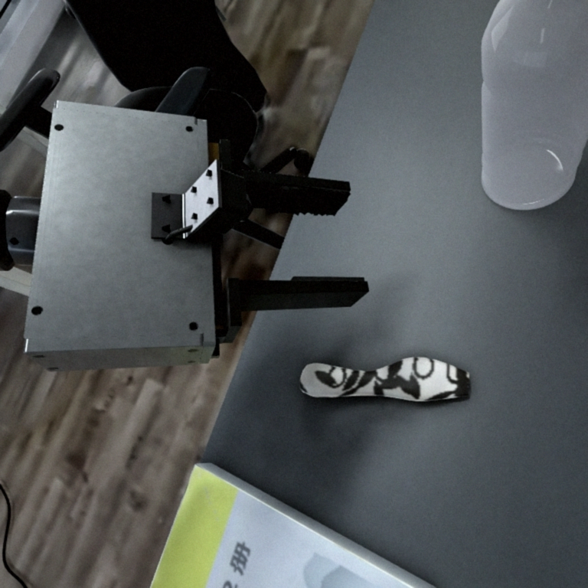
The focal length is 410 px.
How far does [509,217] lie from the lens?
0.343m

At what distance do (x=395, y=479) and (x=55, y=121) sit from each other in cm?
32.4

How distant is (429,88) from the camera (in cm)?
41.7

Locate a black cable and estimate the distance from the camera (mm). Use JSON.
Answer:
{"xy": [8, 569], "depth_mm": 1334}

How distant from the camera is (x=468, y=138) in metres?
0.381

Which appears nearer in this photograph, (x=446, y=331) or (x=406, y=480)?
(x=406, y=480)

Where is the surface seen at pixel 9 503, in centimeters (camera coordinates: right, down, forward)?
(-99.6, 73.3, 143.3)

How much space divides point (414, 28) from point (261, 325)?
14.43 inches

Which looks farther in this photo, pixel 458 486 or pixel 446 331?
pixel 446 331

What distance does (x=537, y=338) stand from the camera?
0.305m

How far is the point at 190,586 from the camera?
323 mm

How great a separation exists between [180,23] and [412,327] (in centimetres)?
85.3

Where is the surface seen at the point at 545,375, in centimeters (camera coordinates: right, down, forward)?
(18.1, 5.9, 29.5)

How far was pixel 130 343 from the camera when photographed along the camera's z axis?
0.622 ft

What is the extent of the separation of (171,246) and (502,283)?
0.847ft

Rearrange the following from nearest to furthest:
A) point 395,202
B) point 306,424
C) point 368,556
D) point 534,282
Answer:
point 368,556 → point 534,282 → point 306,424 → point 395,202

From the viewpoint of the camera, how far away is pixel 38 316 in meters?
0.183

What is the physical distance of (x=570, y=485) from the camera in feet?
0.883
